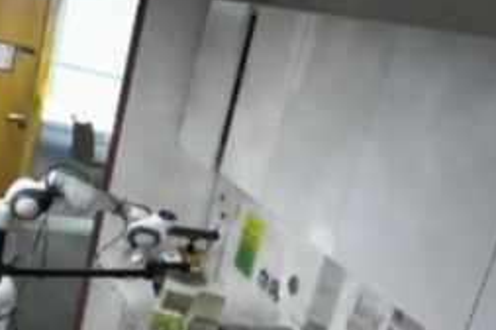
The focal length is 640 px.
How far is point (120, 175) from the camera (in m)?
3.295
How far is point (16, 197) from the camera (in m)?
2.021
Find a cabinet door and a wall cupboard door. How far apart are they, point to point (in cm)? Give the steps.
Cabinet door: at (277, 63), depth: about 250.0 cm
Wall cupboard door: at (436, 112), depth: about 168.7 cm
Gap across the image: about 59.2 cm
Depth gap = 250.0 - 168.7 = 81.3 cm
Total distance = sqrt(gap across the image^2 + depth gap^2) = sqrt(59.2^2 + 81.3^2) = 100.6 cm
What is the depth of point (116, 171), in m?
3.276
